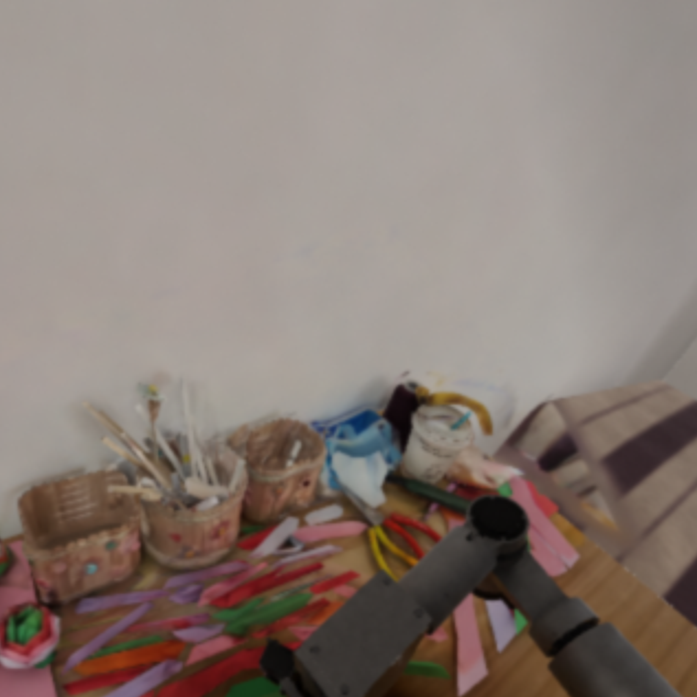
1. Can you tell how far the basket seen at [102, 533] is from the camera, in centimetres? Number only.
39.5
2. Length of the straight line joining the pinkish-brown container seen at [280, 498] and the blue tissue pack seen at [341, 438], in centimetres? Number only.
15.7
3. Identify whichever of the blue tissue pack seen at [341, 438] and the pinkish-brown container seen at [280, 498] lies farther from the camera.
blue tissue pack
4. What is the depth value of the white tissue seen at [366, 476], in centimetres? Number only.
64.8
5. Does the surface at [462, 506] or the surface at [216, 548] sit farther from the camera?
surface at [462, 506]
6. Report the depth value at the surface at [256, 682]. (in centimetres) Number only.
39.7
7. nearer the camera? the surface at [275, 563] or the surface at [381, 585]
surface at [381, 585]
8. Depth reading at the surface at [480, 522], in centimetres? Number only.
39.9
